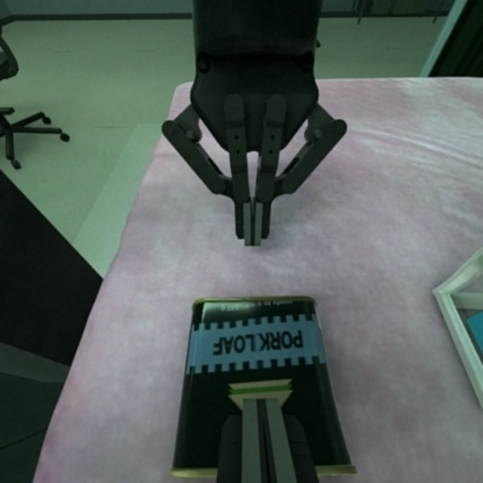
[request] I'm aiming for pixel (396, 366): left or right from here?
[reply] right
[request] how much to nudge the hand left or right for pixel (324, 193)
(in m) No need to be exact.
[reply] right by 0.10 m
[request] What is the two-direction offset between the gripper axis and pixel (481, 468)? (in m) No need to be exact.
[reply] right by 0.14 m and down by 0.08 m
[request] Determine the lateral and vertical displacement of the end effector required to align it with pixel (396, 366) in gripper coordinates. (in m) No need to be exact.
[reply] right by 0.11 m and down by 0.04 m
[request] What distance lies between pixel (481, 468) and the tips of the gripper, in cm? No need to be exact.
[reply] 17 cm
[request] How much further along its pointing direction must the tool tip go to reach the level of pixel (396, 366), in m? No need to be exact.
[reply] 0.09 m
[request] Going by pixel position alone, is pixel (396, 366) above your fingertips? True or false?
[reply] true
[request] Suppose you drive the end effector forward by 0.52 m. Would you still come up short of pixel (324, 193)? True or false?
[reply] false
